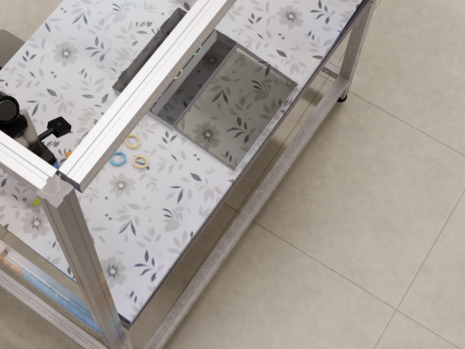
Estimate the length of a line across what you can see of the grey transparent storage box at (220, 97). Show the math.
Real size ≈ 25.5 cm
Edges: (188, 74), (264, 130)
Apparent size = √((264 - 188)² + (130 - 74)²) = 94 px
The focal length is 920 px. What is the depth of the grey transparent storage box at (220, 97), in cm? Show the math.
Distance = focal length · real size / apparent size = 920 · 25.5 / 94 = 249.6 cm
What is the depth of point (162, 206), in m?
2.291
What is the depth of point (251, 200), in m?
2.912
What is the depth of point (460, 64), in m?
3.310
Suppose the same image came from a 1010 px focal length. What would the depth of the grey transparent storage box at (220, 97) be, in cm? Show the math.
Distance = focal length · real size / apparent size = 1010 · 25.5 / 94 = 274.0 cm
